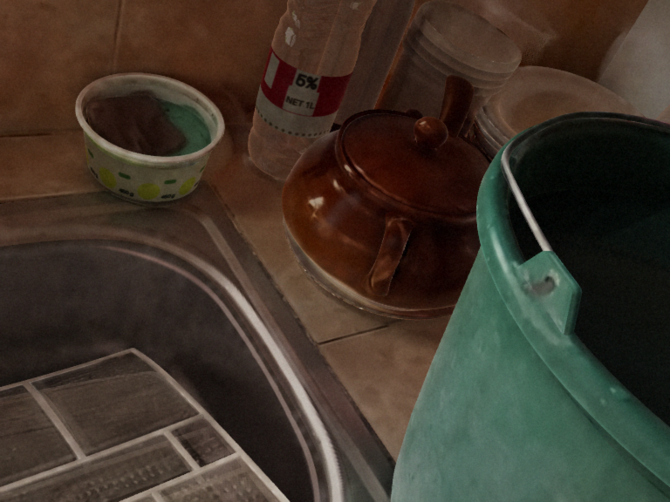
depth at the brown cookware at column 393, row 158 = 23 inches.
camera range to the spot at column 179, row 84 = 27 inches.
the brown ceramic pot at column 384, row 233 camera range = 23 inches.
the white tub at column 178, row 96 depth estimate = 28 inches.
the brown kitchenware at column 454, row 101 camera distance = 27 inches.
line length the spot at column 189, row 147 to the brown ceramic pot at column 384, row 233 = 9 inches.
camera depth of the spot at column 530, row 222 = 11 inches.
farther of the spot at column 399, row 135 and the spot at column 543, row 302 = The spot at column 399, row 135.
